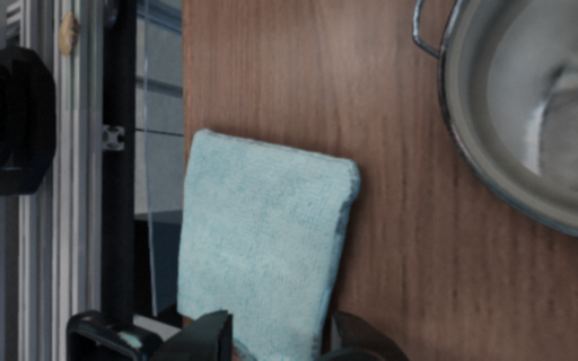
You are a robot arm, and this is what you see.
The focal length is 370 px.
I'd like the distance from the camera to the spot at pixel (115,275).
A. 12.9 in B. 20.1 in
A
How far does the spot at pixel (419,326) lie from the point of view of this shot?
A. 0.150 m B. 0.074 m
A
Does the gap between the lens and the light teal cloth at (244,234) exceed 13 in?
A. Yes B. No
B
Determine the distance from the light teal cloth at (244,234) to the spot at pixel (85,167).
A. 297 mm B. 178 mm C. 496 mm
B
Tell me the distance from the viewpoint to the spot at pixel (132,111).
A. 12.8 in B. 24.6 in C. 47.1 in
A
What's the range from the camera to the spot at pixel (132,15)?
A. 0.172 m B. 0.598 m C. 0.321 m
C
